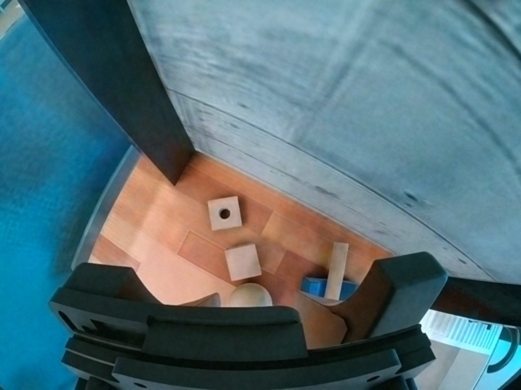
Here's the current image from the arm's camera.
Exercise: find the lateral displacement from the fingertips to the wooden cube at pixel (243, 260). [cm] left 1.0 cm
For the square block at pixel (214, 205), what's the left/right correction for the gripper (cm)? left 3.8 cm
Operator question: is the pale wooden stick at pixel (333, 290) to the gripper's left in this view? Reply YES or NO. NO
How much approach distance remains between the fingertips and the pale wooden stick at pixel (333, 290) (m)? 0.037 m
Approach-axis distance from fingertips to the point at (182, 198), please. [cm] 10.9 cm
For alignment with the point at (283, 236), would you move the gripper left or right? right
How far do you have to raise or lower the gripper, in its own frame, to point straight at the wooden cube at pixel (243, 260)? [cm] down 1.1 cm
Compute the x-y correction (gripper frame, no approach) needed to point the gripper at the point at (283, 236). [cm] right 3.0 cm / down 1.3 cm
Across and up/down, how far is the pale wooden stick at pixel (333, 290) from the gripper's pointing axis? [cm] right 7.5 cm / down 4.4 cm
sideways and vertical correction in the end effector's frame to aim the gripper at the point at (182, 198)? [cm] left 7.6 cm / up 2.4 cm
